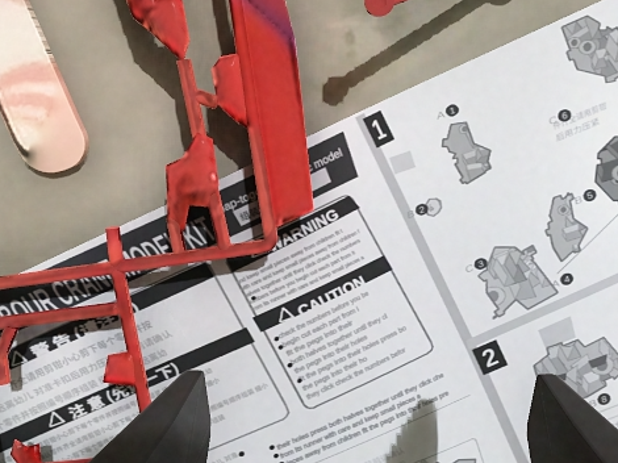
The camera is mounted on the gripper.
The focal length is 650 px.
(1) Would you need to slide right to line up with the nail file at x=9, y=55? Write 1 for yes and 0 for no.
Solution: 0
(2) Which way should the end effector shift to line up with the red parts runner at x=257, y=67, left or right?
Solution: Left.
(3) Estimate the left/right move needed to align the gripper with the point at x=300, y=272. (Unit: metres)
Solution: 0.015 metres to the left.
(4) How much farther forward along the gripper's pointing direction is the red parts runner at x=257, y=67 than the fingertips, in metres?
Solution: About 0.044 metres.
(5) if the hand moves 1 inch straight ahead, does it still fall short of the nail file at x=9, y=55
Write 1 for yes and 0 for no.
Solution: 1
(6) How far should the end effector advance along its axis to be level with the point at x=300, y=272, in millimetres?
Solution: About 41 millimetres.
